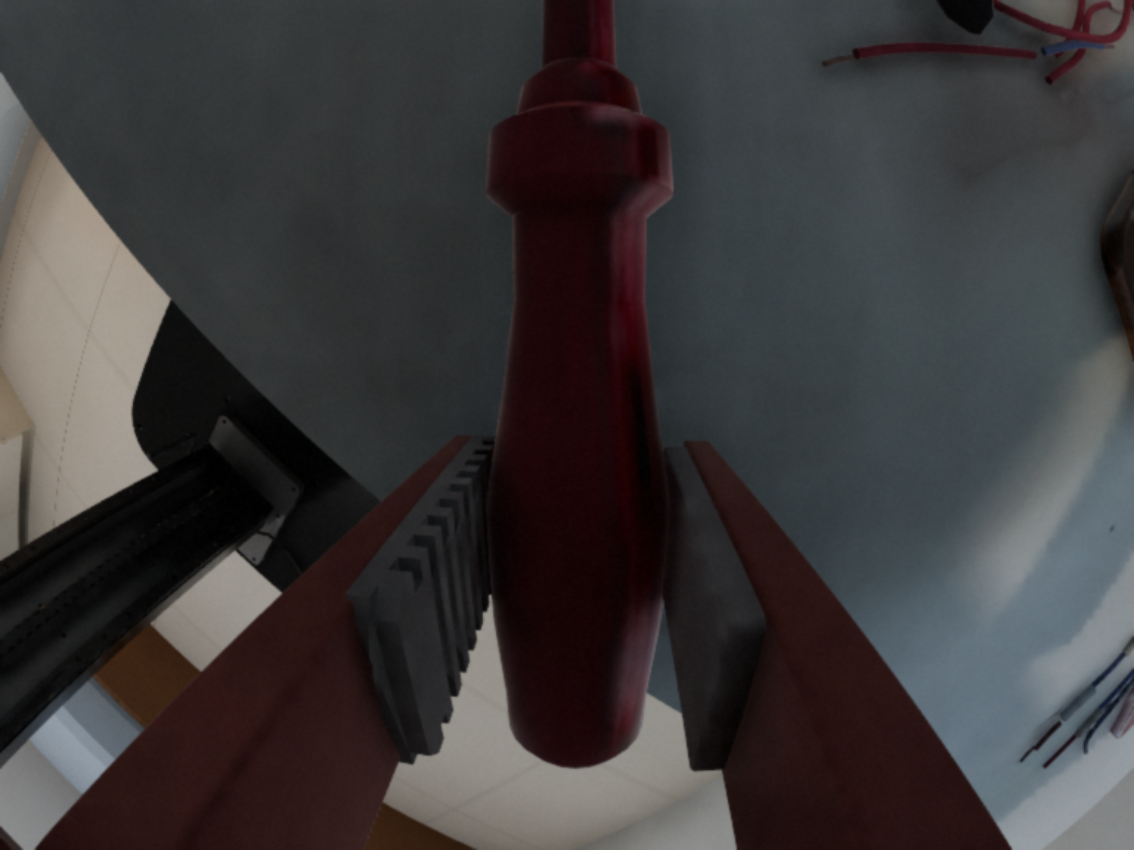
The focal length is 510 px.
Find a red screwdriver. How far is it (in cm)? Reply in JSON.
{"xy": [563, 174], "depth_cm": 4.7}
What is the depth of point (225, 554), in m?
0.525
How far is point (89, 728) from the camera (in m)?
0.783
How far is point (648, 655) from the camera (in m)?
0.065
